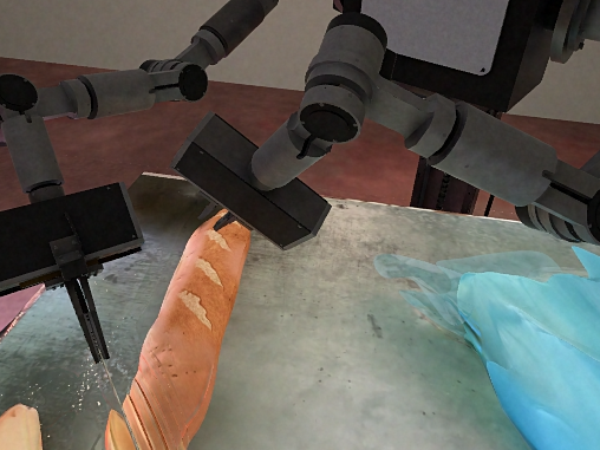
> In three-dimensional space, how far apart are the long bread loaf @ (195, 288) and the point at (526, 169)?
I get 464 millimetres.
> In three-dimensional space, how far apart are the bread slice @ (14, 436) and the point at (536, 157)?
I get 602 millimetres.
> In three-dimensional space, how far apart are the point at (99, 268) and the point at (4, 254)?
I get 92 millimetres.
